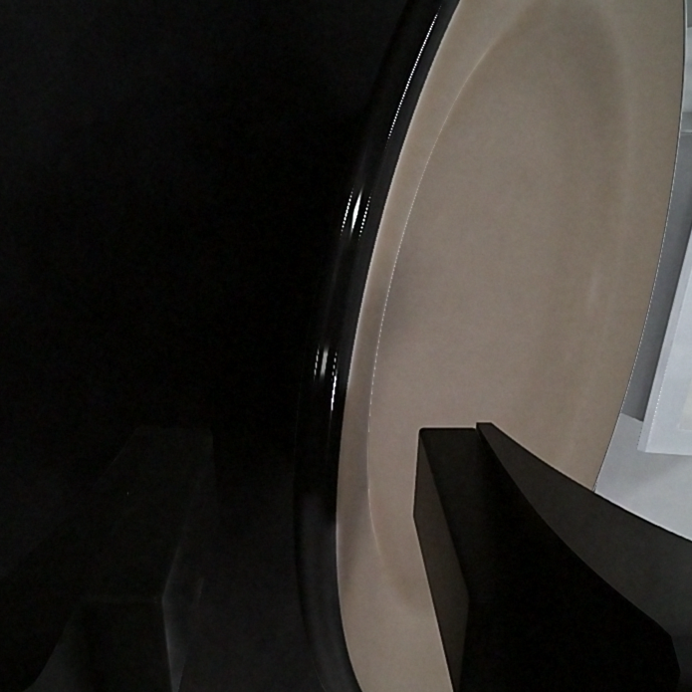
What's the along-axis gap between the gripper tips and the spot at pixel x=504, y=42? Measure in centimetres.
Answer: 6.3cm
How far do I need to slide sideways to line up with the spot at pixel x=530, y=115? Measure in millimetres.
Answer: 62mm to the right
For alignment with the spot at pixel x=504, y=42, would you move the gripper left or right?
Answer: right
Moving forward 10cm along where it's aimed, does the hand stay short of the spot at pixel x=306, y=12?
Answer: nope
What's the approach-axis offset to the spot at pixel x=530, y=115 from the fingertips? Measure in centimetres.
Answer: 10.0cm
